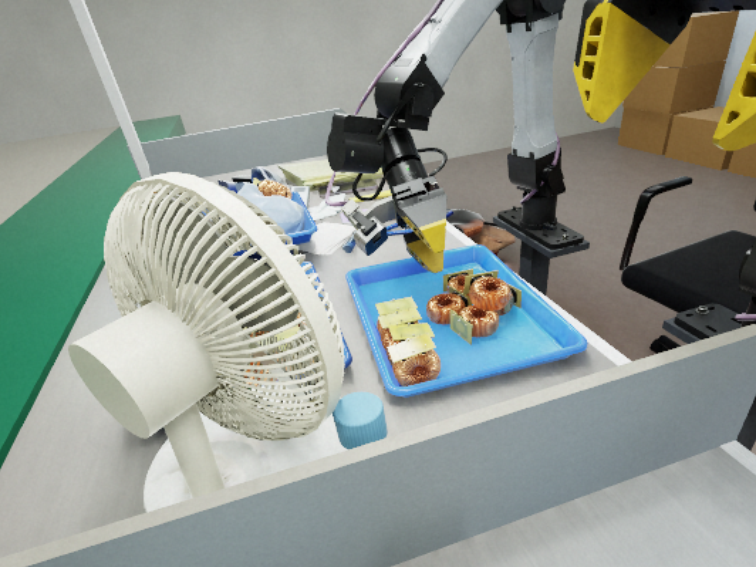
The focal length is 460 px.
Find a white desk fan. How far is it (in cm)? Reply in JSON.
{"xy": [195, 407], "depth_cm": 35.9}
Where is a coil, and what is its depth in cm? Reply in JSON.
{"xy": [496, 293], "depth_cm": 60.4}
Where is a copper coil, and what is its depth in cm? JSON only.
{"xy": [424, 368], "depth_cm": 52.5}
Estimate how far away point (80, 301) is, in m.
0.819
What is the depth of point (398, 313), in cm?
57.7
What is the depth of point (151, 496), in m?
0.403
